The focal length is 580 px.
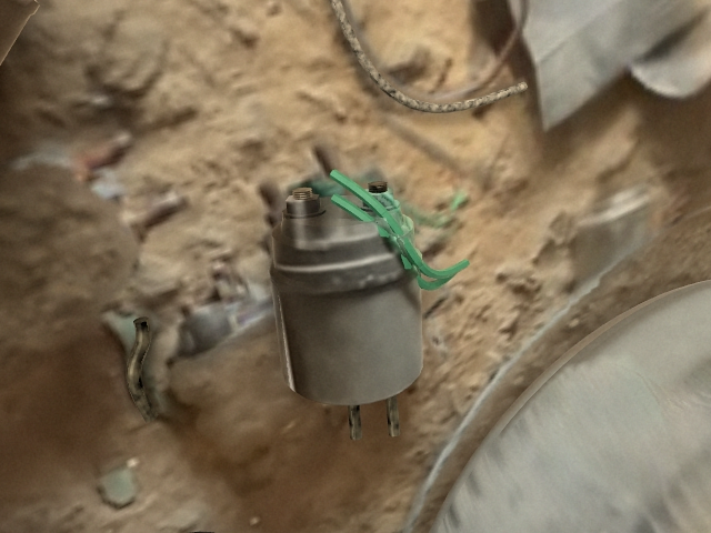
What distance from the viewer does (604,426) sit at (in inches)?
10.29

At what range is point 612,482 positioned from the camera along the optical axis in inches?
9.57

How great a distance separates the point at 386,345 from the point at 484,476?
0.388 feet

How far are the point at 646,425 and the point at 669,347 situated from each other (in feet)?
0.160

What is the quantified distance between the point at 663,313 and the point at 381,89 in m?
0.190

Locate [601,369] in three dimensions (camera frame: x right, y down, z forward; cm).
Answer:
(12.2, 5.1, 28.7)

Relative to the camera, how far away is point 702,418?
243mm

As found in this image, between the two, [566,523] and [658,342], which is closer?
[566,523]

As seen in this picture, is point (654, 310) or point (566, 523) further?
point (654, 310)

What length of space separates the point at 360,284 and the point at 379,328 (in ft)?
0.062

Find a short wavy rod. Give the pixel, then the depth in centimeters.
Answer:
[138, 395], 24.1 centimeters

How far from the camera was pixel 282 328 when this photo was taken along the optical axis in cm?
22.6

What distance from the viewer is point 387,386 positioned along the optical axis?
0.223 m

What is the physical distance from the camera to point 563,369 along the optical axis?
303mm

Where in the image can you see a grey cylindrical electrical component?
(330, 352)

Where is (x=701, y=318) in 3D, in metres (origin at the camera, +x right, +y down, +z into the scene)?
(0.174, 0.026, 0.290)

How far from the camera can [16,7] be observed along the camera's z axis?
6.22 inches

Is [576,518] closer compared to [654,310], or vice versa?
[576,518]

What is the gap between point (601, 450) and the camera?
0.254 m
